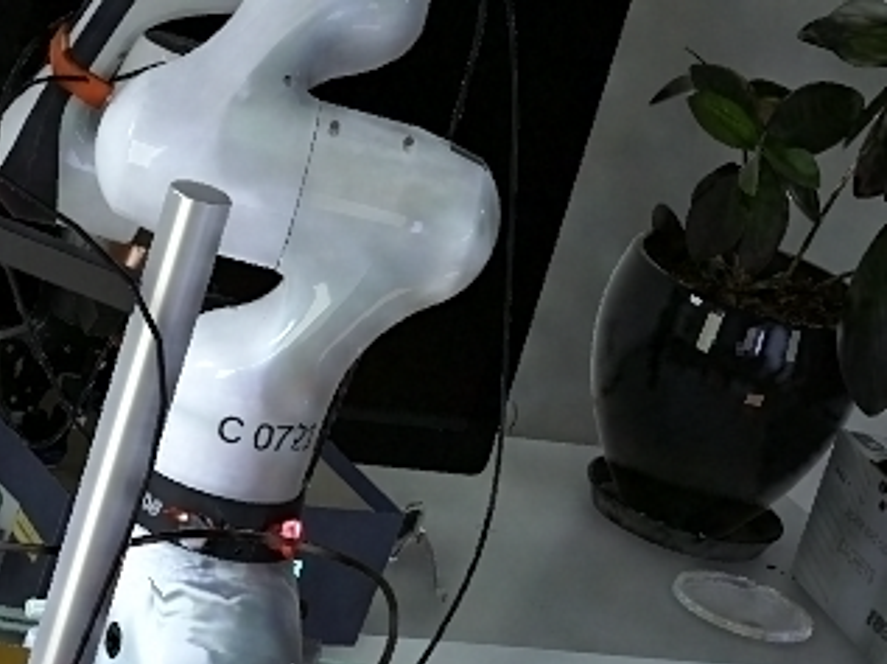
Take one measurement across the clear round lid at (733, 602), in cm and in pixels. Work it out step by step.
True size ~ 11.9 cm
Edge pixels: (674, 583), (810, 628)
Size in the image = sqrt((810 - 674)**2 + (628 - 583)**2) = 143 px
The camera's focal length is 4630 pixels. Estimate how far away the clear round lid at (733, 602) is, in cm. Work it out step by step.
Depth = focal length * true size / size in the image = 4630 * 11.9 / 143 = 385.3 cm
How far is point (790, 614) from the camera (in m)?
3.908
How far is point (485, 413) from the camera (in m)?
3.883
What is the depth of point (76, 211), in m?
3.316
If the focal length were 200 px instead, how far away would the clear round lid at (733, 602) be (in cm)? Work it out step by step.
Depth = focal length * true size / size in the image = 200 * 11.9 / 143 = 16.6 cm
